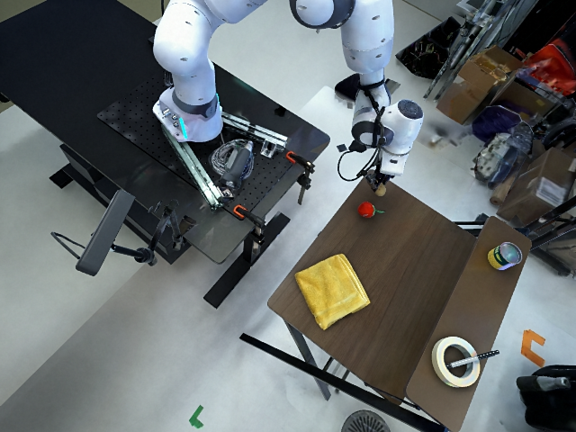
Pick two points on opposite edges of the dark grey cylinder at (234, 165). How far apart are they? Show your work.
Real span ≈ 12.9 cm
Edge pixels: (228, 186), (241, 147)
Span in pixels = √((241 - 228)² + (186 - 147)²) = 41 px
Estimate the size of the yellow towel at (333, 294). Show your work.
Real span ≈ 17.0 cm
Edge pixels: (317, 262), (345, 315)
Span in pixels = √((345 - 317)² + (315 - 262)²) = 60 px
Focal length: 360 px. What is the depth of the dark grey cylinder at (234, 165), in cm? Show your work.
Depth = focal length · real span / span in pixels = 360 · 12.9 / 41 = 113.3 cm
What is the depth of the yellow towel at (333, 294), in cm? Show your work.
Depth = focal length · real span / span in pixels = 360 · 17.0 / 60 = 102.0 cm
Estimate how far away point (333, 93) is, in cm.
245.1
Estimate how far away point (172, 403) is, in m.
1.482
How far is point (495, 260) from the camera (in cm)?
101.5
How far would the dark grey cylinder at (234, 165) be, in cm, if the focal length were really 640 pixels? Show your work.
Depth = focal length · real span / span in pixels = 640 · 12.9 / 41 = 201.4 cm
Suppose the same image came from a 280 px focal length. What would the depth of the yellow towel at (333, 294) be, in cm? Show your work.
Depth = focal length · real span / span in pixels = 280 · 17.0 / 60 = 79.3 cm
